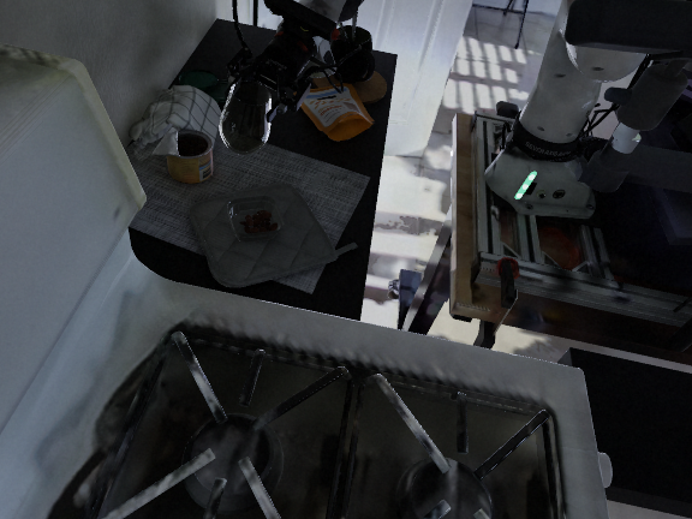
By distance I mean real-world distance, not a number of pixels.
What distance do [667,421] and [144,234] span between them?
1403 mm

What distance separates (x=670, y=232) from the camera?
0.898 metres

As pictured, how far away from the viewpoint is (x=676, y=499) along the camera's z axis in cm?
129.9

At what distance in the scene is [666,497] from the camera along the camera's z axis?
51.16 inches

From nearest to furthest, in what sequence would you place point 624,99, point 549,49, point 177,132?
point 624,99, point 549,49, point 177,132

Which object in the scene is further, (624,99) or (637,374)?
(637,374)

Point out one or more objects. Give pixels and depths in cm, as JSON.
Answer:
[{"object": "orange snack pouch", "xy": [330, 121], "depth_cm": 112.5}, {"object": "glass cup", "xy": [239, 114], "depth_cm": 89.7}, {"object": "clear plastic container", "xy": [245, 203], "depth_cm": 92.5}, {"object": "orange can", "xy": [167, 148], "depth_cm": 93.5}, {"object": "gray quilted pot holder", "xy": [270, 255], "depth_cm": 88.5}]

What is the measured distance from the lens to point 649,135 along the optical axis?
109.0cm

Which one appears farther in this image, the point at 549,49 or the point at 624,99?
the point at 549,49

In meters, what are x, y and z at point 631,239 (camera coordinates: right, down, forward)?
(0.517, -0.036, 0.973)

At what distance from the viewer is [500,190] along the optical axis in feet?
3.441

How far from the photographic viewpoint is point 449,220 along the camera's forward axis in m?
1.171

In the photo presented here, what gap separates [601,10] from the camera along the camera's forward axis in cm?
33.3

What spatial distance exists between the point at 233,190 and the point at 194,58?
48.8 centimetres

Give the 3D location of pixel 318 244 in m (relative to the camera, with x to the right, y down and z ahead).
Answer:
(-0.048, -0.026, 0.919)

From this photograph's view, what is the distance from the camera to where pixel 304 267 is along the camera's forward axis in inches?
34.69

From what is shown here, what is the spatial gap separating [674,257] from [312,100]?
2.617 feet

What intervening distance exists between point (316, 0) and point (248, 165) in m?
0.327
